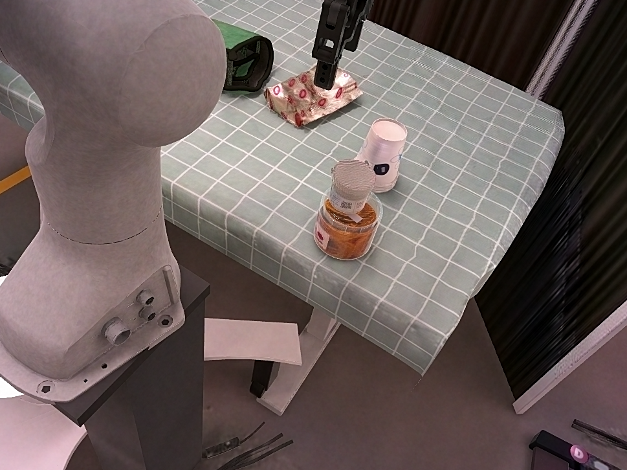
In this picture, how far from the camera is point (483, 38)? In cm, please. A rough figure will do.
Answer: 124
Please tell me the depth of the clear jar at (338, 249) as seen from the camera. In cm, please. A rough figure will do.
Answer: 71
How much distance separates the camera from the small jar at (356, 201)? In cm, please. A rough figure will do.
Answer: 67
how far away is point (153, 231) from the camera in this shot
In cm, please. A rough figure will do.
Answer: 53
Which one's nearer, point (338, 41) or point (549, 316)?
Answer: point (338, 41)
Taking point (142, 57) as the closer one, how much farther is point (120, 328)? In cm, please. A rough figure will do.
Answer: 22
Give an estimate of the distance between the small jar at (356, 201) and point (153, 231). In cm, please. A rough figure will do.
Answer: 26
